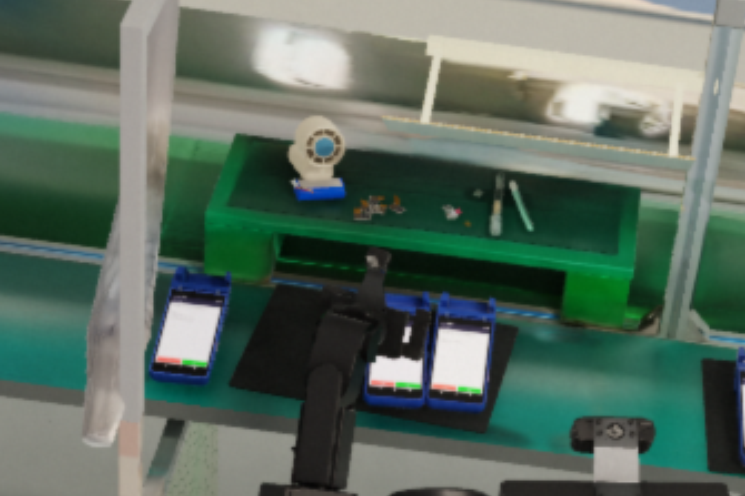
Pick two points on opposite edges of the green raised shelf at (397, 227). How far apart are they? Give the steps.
Physical size ≈ 60.8 cm
Endpoints: (209, 202), (635, 259)
Size in pixels = √((635 - 209)² + (259 - 202)²) = 430 px
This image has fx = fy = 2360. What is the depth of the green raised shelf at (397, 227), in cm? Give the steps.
Depth = focal length × physical size / size in pixels = 2360 × 60.8 / 430 = 333.7 cm
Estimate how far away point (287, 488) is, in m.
2.879
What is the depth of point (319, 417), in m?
2.910
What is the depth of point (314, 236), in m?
3.319
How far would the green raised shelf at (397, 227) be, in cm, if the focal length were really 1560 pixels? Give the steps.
Depth = focal length × physical size / size in pixels = 1560 × 60.8 / 430 = 220.6 cm
